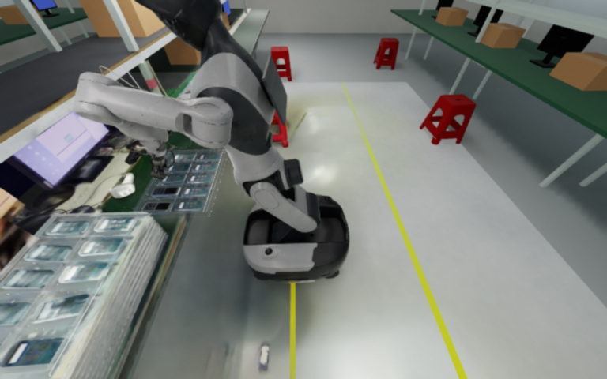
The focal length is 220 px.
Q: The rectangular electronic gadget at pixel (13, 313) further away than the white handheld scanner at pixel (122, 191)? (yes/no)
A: no
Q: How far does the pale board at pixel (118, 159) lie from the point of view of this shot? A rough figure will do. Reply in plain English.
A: The pale board at pixel (118, 159) sits 123 cm from the camera.
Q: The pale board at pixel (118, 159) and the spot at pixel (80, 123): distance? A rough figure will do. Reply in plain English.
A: The distance of the pale board at pixel (118, 159) from the spot at pixel (80, 123) is about 23 cm.
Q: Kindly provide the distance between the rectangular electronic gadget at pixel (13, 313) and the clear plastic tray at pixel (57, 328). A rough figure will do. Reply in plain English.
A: distance from the rectangular electronic gadget at pixel (13, 313) to the clear plastic tray at pixel (57, 328) is roughly 15 cm
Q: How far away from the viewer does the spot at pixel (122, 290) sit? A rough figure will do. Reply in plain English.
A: The photo places the spot at pixel (122, 290) at a depth of 68 cm.
